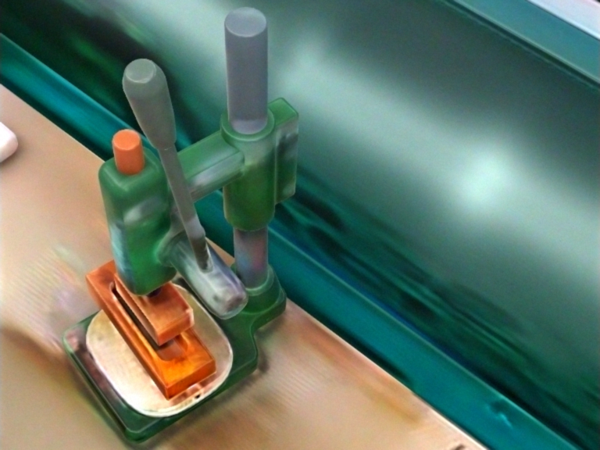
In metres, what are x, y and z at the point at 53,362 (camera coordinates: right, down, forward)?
(-0.246, 0.137, 1.071)

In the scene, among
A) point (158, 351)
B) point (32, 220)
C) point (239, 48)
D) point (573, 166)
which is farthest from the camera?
point (573, 166)

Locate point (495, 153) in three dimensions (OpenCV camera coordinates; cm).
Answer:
(23.1, -8.4, 126.8)

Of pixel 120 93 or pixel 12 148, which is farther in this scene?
pixel 120 93

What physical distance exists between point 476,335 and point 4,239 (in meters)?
0.514

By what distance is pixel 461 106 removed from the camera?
1311 millimetres

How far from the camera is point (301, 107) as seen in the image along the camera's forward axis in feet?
4.278

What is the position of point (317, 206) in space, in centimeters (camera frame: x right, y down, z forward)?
(2.0, -2.1, 121.5)

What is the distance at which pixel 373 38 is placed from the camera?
1378 millimetres

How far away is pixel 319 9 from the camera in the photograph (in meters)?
1.407

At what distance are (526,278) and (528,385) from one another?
0.429 ft

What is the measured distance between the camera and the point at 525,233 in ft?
3.936

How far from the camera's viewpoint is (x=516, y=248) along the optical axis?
1.187 metres

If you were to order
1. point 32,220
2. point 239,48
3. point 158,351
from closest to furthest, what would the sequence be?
point 239,48 < point 158,351 < point 32,220

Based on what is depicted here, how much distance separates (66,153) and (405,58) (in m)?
0.439

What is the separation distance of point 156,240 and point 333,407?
27.3 centimetres

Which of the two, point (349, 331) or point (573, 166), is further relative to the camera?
point (573, 166)

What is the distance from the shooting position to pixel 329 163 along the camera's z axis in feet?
4.109

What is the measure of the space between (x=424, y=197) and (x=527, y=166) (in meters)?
0.134

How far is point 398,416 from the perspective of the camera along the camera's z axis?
3.431 feet

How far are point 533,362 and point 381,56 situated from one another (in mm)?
457

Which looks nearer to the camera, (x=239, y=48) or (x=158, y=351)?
(x=239, y=48)

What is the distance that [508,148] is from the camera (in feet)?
4.176
